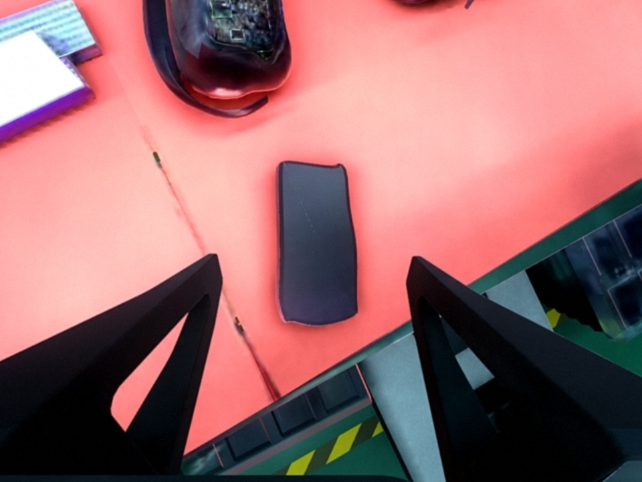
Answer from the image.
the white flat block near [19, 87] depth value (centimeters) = 14.7
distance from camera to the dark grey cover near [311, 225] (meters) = 0.162
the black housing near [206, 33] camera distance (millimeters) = 130
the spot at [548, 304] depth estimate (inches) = 34.8
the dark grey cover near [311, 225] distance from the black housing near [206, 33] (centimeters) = 9.6
